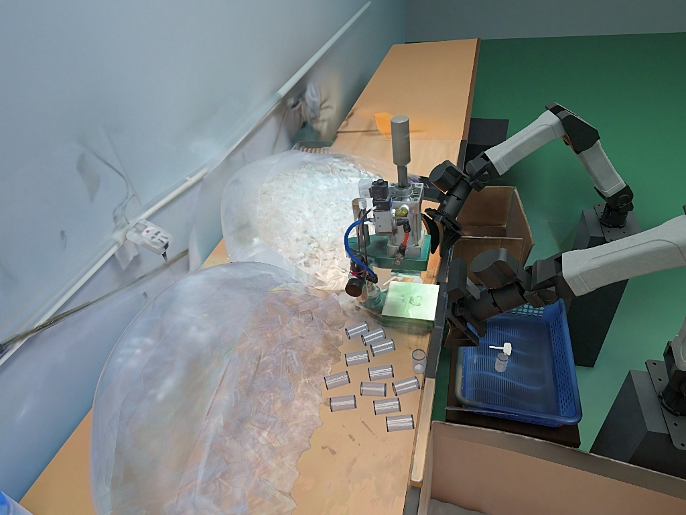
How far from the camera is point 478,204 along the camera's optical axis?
5.577 feet

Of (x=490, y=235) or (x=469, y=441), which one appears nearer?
(x=469, y=441)

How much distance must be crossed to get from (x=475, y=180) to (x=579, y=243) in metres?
0.514

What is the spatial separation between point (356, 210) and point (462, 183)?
0.370m

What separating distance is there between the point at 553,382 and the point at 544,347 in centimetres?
11.7

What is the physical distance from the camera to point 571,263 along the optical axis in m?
0.712

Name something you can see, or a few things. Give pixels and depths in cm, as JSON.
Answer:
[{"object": "clear tube", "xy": [410, 385], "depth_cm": 92.3}]

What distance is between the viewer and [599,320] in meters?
1.450

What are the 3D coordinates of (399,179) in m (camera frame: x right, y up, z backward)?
(0.115, 0.159, -0.862)

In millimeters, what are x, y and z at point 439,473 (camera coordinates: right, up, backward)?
(254, -568, -1113)

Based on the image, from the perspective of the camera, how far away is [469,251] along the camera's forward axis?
4.752 ft

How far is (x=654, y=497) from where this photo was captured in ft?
2.838

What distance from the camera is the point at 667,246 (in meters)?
0.616

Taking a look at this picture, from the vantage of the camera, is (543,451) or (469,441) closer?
(543,451)

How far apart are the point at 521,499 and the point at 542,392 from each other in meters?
0.267

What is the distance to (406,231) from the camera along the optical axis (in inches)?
34.42

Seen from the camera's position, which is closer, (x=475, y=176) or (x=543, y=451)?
(x=543, y=451)

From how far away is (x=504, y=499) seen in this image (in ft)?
3.579
